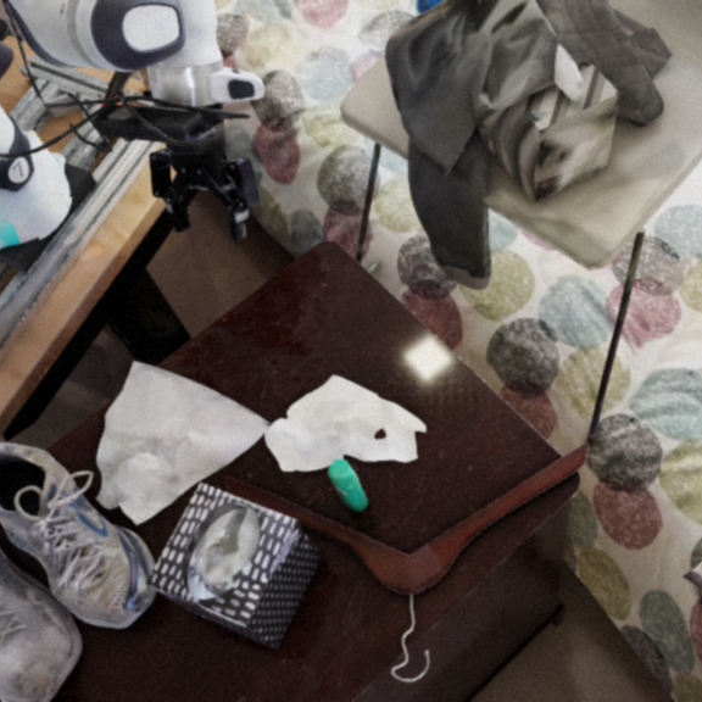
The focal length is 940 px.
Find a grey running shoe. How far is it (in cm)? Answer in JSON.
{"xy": [116, 556], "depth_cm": 103.5}
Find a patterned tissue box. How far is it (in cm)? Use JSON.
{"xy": [206, 555], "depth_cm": 94.9}
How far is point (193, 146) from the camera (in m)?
1.12
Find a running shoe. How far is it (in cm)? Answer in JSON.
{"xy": [22, 619], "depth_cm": 100.9}
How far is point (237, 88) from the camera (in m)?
1.11
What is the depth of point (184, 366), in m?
1.20
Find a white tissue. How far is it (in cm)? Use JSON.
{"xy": [174, 441], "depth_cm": 112.7}
